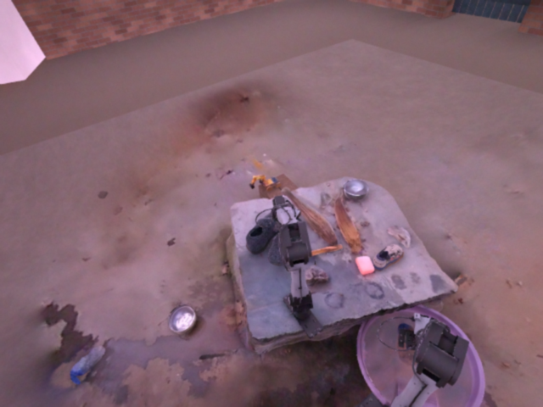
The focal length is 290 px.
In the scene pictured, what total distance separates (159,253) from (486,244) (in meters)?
2.046

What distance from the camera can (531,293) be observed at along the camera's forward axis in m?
1.475

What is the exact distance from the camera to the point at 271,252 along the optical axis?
1342mm

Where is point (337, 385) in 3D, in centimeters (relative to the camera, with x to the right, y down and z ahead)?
(29.5, 81.7, 128.8)

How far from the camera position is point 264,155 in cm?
258.9

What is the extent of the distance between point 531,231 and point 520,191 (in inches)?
14.76

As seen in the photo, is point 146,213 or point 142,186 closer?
point 146,213

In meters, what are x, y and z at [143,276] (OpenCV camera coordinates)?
(-0.805, 0.463, 1.809)

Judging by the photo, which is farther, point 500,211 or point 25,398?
point 500,211

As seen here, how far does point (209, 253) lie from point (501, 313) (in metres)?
1.636

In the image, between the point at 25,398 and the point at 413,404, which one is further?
the point at 25,398

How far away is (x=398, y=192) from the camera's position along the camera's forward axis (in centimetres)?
208.9

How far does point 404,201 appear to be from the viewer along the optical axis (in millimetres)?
2024

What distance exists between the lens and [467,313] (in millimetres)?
1442

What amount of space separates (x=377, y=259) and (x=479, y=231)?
96.1cm

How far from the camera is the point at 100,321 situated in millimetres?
1627

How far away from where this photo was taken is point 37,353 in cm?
153.8
